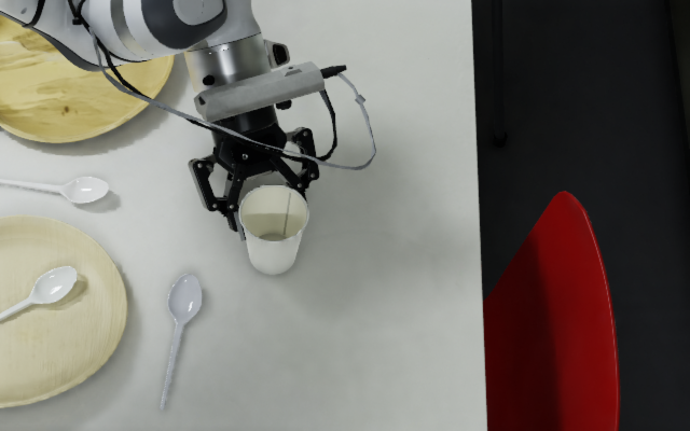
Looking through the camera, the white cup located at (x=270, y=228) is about 1.67m away.
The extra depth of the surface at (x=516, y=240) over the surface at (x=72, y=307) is 0.99m.
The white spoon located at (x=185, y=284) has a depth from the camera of 1.62m.
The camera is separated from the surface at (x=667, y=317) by 2.53m.
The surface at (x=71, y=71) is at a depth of 1.79m.
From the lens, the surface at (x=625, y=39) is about 2.88m away.
